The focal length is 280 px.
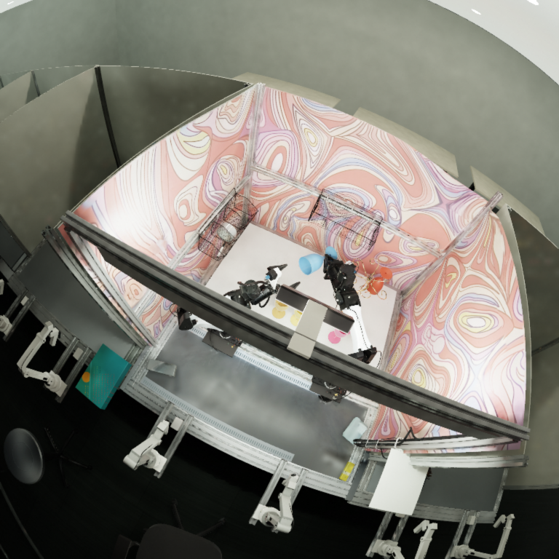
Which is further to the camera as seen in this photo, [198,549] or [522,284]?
[198,549]

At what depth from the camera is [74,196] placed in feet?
5.417

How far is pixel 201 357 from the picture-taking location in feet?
4.377

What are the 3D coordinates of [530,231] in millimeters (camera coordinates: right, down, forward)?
(1242, -236, 953)

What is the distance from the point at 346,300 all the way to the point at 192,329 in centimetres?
82.6

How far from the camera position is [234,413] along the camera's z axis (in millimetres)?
1218

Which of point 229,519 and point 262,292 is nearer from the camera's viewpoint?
point 262,292

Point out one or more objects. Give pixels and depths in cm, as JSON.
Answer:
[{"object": "grey rectangular block", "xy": [160, 368], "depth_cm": 124.0}, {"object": "teal carton", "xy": [98, 374], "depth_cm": 112.8}, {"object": "blue wine glass", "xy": [307, 263], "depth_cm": 122.3}, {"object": "pale blue block", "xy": [351, 434], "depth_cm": 122.5}]

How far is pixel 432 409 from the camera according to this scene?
439 millimetres

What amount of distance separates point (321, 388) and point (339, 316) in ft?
3.132

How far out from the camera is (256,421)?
1.216 m

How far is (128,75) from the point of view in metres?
1.204

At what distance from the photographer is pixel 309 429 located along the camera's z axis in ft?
4.035

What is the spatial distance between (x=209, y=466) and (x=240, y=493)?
30.6 cm

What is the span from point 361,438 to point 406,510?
1.644 feet

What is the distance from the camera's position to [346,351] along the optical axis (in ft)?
4.821

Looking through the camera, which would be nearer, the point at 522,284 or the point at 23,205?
the point at 522,284

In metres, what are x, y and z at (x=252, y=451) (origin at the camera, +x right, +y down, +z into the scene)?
(-0.130, 0.819, 1.133)
